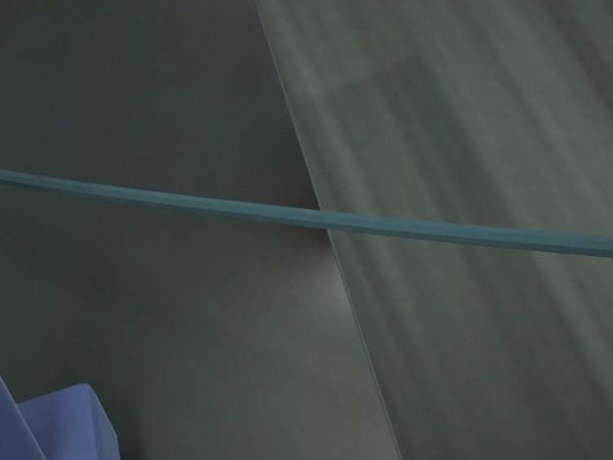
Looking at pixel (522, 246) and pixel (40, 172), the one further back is pixel (40, 172).
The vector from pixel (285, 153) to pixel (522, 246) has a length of 9.5 in.
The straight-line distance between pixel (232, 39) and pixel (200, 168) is 2.5 in.
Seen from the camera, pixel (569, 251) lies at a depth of 17.9 in.
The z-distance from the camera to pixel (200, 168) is 27.9 in.
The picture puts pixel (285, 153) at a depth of 27.6 in.
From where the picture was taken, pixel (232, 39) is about 29.6 in away.
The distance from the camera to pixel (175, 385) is 25.3 in.
